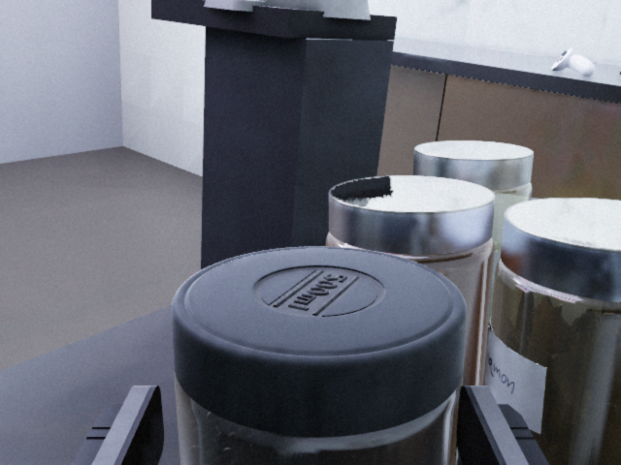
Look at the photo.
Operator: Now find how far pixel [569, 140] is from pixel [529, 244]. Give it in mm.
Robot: They're about 1280 mm apart.
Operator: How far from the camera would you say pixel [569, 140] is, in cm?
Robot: Approximately 137.4 cm.
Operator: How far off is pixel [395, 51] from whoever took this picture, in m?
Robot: Close to 1.616 m.
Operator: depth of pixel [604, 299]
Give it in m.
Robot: The camera is 0.205 m from pixel [604, 299].
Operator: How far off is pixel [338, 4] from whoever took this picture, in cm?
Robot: Maybe 56.2 cm.
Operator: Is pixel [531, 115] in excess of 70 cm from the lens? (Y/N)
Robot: Y
